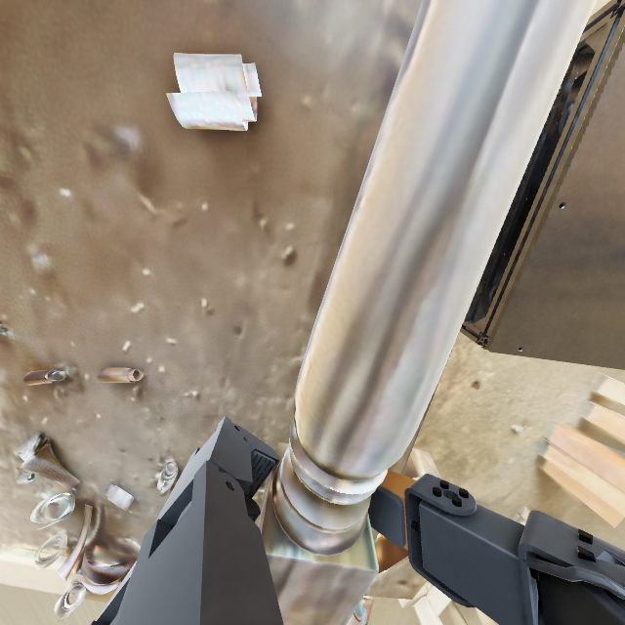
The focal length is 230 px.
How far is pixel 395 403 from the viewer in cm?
7.3

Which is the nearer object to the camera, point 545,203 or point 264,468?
point 264,468

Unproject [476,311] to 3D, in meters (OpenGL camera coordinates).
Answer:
(0.379, 0.003, -0.524)

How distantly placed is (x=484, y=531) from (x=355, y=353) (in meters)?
0.094

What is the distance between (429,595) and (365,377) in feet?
6.224

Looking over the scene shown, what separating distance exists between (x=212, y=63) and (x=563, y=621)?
22.7 centimetres

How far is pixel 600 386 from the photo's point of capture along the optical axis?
0.889 m

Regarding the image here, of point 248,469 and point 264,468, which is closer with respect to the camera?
point 248,469

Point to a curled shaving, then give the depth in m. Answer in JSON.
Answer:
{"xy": [201, 101], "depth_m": 0.087}

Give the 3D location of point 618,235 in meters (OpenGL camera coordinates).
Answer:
(0.501, 0.125, -0.371)

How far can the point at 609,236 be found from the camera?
37.2cm

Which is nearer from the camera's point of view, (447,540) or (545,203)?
(447,540)

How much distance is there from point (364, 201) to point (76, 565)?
425 millimetres

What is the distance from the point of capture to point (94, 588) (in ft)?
0.714

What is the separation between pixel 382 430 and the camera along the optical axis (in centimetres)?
7.6

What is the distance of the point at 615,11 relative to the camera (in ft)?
1.014

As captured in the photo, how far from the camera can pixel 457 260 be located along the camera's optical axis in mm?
60

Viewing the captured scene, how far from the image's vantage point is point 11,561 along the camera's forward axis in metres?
0.226
